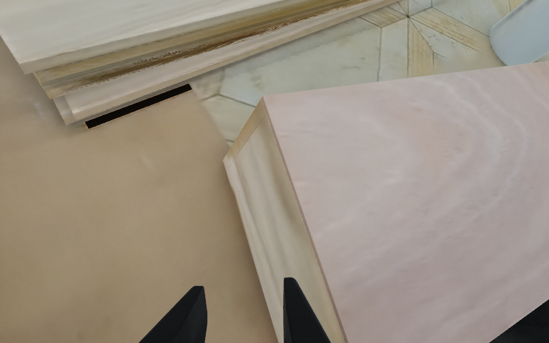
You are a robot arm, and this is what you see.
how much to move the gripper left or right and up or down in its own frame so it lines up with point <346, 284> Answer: 42 millimeters to the right, then 37 millimeters down
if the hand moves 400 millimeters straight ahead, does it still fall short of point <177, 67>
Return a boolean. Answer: false
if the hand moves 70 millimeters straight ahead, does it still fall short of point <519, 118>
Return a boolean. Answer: true
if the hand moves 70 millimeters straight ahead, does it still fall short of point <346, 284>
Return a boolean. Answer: false
